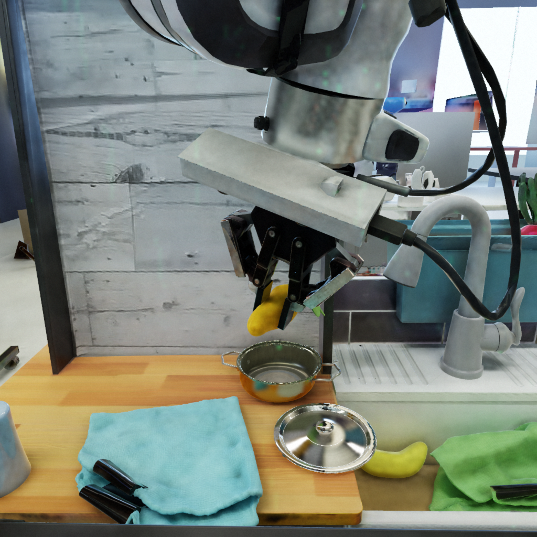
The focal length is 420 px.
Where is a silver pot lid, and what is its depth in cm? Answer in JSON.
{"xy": [318, 429], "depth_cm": 40.0}
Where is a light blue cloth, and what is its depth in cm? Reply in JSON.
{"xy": [192, 465], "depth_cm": 36.2}
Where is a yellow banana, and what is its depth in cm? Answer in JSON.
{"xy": [391, 462], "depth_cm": 46.9}
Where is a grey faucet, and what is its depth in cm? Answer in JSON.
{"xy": [454, 204], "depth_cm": 43.8}
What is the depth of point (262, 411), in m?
0.446
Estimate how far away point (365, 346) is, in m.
0.583
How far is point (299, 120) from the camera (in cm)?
28.8
